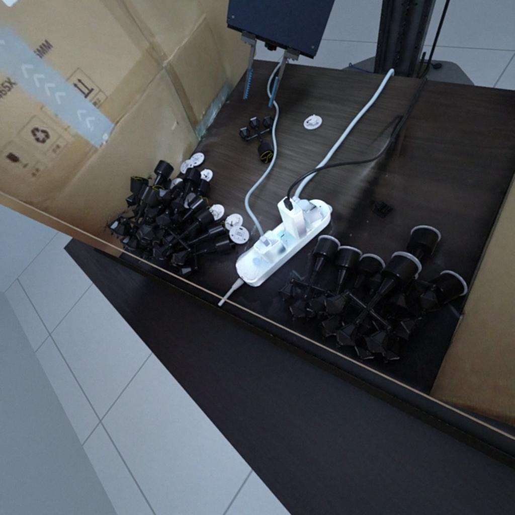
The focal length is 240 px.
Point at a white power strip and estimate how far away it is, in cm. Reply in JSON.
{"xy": [258, 268], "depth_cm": 40.9}
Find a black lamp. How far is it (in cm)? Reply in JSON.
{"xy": [266, 149], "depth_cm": 50.1}
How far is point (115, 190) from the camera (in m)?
0.48
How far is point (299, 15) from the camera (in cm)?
38.4
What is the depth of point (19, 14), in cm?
31.8
